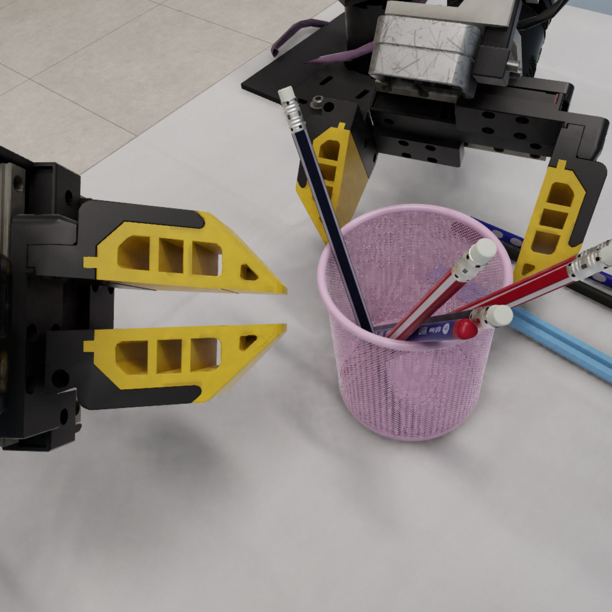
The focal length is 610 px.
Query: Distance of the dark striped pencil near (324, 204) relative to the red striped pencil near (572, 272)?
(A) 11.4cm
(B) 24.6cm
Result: (A)
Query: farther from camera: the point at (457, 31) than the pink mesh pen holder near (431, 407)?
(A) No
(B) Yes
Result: (A)
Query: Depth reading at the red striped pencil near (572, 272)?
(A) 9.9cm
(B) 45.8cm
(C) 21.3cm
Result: (C)
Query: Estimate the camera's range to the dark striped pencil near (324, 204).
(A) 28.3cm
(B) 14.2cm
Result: (A)
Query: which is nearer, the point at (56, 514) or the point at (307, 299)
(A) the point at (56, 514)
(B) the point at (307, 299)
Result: (A)
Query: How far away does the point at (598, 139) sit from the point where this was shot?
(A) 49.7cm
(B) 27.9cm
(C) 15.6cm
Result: (B)
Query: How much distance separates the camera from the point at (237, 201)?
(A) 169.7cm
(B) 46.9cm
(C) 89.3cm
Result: (B)
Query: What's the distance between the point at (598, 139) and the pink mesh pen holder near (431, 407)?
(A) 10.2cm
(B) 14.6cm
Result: (B)
